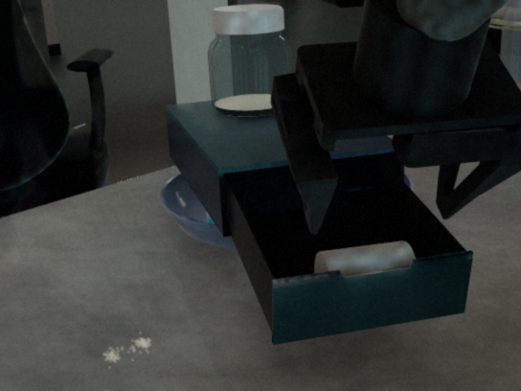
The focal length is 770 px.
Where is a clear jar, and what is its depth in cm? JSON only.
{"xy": [262, 55], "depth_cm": 70.2}
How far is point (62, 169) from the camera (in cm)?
188.6
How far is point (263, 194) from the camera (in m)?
0.680
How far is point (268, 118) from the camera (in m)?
0.721
